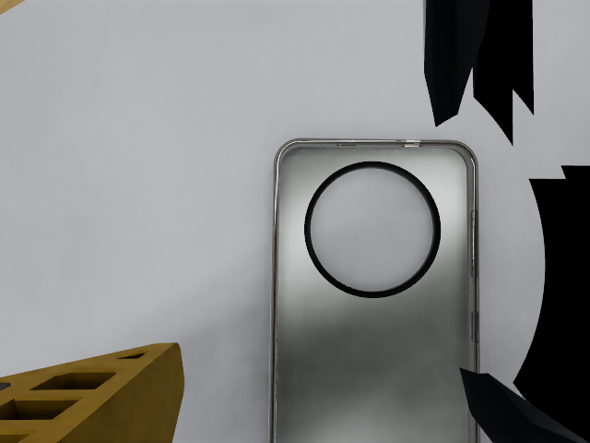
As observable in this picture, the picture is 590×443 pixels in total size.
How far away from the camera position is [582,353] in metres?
0.014

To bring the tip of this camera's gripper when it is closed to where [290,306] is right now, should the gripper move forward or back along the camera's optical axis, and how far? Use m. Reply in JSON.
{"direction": "forward", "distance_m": 0.058}

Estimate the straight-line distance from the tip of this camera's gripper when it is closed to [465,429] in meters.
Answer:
0.083

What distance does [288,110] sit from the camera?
16.3 centimetres

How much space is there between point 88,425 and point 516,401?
61mm

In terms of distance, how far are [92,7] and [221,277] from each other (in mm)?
121

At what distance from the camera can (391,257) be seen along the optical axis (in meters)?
0.159

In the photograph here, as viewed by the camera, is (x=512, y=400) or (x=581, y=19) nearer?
(x=512, y=400)

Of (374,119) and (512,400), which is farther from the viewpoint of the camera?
(374,119)

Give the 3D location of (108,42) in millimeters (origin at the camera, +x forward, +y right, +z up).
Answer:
(167, -75, 72)

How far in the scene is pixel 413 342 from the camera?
154mm

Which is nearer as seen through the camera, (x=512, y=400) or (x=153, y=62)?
(x=512, y=400)

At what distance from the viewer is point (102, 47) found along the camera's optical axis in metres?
0.168

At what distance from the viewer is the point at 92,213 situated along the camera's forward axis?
6.48 inches

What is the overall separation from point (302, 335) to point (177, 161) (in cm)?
8.4

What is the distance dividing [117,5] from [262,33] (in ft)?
0.196

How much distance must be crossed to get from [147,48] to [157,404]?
0.138 m

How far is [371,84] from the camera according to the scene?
0.162m

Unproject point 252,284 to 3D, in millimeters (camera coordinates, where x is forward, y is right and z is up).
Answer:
(160, -17, -25)

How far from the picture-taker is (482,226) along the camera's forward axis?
0.517 ft

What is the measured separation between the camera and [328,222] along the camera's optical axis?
16.0 centimetres

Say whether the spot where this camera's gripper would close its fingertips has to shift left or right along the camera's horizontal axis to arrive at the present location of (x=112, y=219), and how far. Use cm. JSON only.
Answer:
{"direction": "left", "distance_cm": 9.3}

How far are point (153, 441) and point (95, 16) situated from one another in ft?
0.530

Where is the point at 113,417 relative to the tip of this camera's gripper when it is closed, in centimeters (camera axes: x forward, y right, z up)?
(-3.3, -5.0, 0.2)

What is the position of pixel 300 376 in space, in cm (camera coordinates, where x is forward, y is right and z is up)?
(15.6, 0.2, -5.9)
